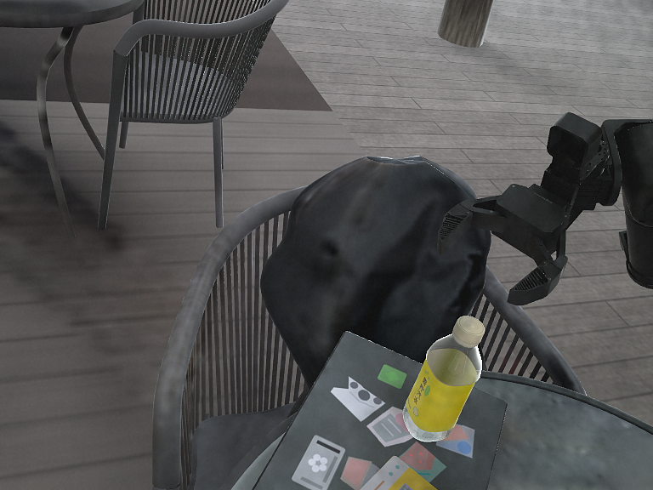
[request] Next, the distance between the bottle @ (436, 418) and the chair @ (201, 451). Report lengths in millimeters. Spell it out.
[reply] Five hundred fourteen millimetres
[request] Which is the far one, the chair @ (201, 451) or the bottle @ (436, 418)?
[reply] The chair
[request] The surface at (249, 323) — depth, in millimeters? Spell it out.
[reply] One thousand one hundred sixty-three millimetres
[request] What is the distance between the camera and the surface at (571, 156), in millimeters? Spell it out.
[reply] Seven hundred eighty-one millimetres
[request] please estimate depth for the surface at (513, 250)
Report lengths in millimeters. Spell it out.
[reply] Two thousand six hundred thirty-five millimetres
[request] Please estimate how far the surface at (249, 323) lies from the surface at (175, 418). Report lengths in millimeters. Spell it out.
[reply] Three hundred forty-three millimetres
